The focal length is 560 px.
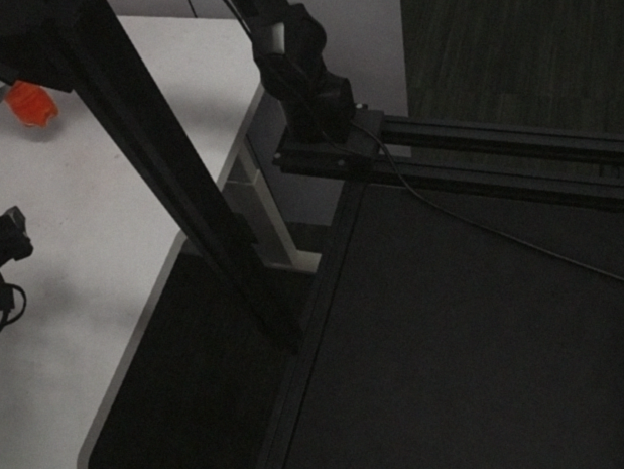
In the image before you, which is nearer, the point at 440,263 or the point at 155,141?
the point at 155,141

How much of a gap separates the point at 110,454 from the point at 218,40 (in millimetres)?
1056

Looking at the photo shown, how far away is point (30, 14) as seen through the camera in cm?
29.9

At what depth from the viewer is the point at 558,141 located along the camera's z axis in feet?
2.387

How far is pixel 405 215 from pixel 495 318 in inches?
7.15

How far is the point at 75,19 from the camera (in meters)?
0.283

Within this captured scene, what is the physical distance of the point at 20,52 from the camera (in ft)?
0.992

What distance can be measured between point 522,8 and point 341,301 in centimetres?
169.8

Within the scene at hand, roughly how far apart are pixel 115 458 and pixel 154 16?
1.057 metres

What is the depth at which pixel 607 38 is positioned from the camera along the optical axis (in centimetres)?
181.8

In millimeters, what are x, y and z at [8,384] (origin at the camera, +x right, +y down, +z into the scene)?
(-392, 195, 741)

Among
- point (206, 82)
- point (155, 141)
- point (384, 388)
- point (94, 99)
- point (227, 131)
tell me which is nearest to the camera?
point (94, 99)

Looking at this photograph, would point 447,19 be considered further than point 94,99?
Yes

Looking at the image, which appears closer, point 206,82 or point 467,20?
point 206,82

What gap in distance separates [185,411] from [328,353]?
3.007 feet

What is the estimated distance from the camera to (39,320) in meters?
0.783

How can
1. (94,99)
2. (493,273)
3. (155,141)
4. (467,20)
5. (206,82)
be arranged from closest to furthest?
(94,99) → (155,141) → (493,273) → (206,82) → (467,20)

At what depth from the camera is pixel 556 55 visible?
1824 millimetres

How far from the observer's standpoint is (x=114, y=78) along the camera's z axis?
1.027ft

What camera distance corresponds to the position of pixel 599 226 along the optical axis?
2.230ft

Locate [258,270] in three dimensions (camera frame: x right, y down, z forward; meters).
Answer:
(-0.050, 0.035, 0.535)

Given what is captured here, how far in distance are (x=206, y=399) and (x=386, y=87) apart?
90.2 cm

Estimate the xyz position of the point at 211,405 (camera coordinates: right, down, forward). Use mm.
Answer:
(-259, 442, 1450)
